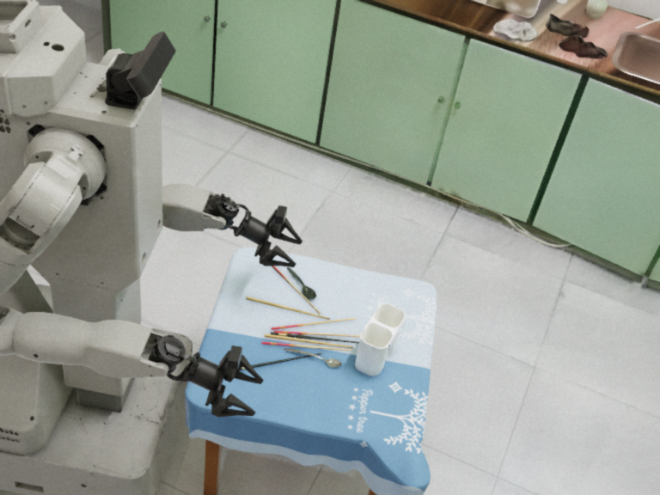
Q1. Which one is less deep in the scene, pixel (14, 33) or the pale rag at (531, 33)?
A1. Pixel (14, 33) is the nearer one.

Q2. Estimate the distance from the camera to the white double utensil holder at (389, 318). Measure in meters.
A2. 2.2 meters from the camera.

Q3. What distance is pixel (325, 388) from the camera at (meters)?
A3. About 2.1 meters from the camera.

Q4. What's the length of the vector from the pale rag at (531, 33) to the white double utensil holder at (389, 318) (meters)?
A4. Around 1.3 meters, point to point.

